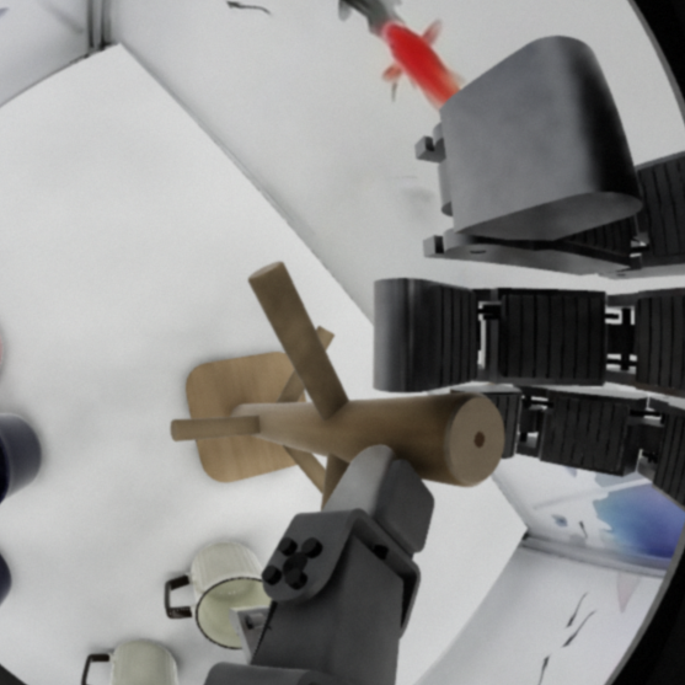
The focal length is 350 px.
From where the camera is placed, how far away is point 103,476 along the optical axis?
10.88 inches

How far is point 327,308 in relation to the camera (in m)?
0.421

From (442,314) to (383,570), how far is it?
0.186 ft

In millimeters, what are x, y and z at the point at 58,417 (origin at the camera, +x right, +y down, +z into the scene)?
(-286, 74, 264)

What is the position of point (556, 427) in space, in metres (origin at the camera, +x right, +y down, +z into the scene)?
(0.069, 0.027, 0.095)

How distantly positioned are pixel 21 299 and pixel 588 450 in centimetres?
45.9

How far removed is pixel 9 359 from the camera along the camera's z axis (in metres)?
0.244

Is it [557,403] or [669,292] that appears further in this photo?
[557,403]

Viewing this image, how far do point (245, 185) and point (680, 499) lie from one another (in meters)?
0.466

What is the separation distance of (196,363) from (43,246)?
0.229 meters

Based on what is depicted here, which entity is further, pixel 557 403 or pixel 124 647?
pixel 124 647

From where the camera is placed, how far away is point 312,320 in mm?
409

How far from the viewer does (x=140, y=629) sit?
0.821ft

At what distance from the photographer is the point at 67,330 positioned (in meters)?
0.281

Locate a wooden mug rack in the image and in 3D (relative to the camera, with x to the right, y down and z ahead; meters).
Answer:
[459, 433], at (0.027, 0.021, 0.076)

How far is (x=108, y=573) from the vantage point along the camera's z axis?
25.3 centimetres

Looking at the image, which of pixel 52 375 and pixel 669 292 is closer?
pixel 669 292

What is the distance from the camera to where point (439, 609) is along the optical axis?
42.6 cm
